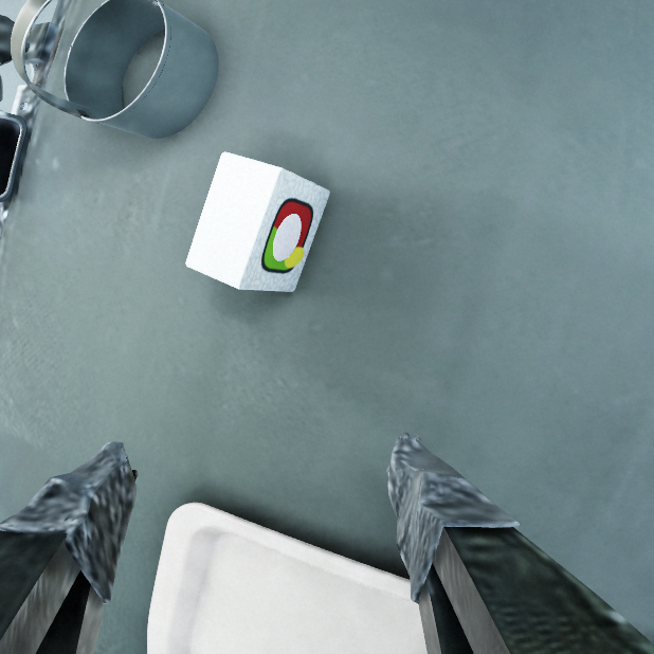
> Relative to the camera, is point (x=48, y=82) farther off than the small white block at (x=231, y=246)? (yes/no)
Yes
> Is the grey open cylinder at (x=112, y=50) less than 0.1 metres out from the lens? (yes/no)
No
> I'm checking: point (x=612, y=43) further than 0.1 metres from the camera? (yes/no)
Yes
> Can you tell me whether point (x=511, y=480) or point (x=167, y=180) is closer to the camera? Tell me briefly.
Looking at point (x=511, y=480) and point (x=167, y=180), what sits nearer the lens is point (x=511, y=480).
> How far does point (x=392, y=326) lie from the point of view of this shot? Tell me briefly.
In this image, the depth of point (x=392, y=326) is roughly 0.182 metres.
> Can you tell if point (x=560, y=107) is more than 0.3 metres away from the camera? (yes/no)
No
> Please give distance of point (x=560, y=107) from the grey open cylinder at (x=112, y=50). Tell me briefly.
Straight-line distance, point (x=560, y=107) to the grey open cylinder at (x=112, y=50): 0.182 metres.
